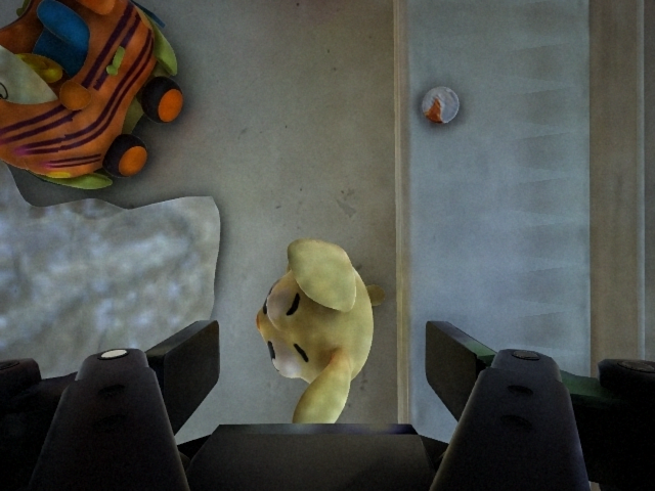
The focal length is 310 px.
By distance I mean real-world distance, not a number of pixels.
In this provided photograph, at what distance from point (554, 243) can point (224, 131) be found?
204 mm

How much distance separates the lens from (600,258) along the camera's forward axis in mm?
139

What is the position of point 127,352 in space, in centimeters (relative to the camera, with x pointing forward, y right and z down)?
(6.8, -4.4, 2.3)

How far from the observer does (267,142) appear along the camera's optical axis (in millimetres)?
215

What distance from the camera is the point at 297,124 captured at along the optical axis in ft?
0.70

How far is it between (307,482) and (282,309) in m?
0.09

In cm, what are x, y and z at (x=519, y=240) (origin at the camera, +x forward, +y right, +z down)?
(14.3, 8.8, -0.2)

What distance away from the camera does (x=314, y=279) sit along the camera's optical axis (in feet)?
0.28

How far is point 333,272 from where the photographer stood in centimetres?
9.3

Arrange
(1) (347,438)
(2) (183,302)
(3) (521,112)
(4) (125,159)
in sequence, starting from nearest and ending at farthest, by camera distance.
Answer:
1. (1) (347,438)
2. (3) (521,112)
3. (4) (125,159)
4. (2) (183,302)

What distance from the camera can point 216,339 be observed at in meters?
0.11

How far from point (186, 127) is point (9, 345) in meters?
0.18

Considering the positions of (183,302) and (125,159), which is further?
(183,302)

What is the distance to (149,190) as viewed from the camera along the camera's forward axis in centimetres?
21.5

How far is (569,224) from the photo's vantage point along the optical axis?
0.468ft

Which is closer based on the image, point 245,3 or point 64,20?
point 64,20

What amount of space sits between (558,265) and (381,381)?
131 millimetres

